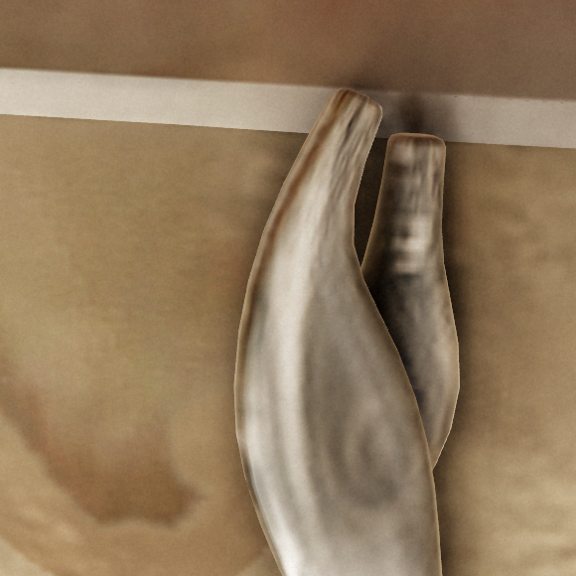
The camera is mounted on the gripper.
est. distance the spot at pixel 366,421 to the silver pliers seen at 320,423 ... 0.2 inches
est. distance the spot at pixel 67,134 to the spot at pixel 387,336 ... 1.9 inches
est. distance the spot at pixel 163,355 to the spot at pixel 128,317 ... 0.3 inches
est. distance the spot at pixel 224,99 to the spot at pixel 15,83 ... 1.0 inches
the silver pliers seen at 320,423 distance from viewpoint ... 3.3 inches
depth reading for the spot at pixel 387,336 ... 3.3 inches
measured depth of the spot at pixel 15,83 ... 3.6 inches
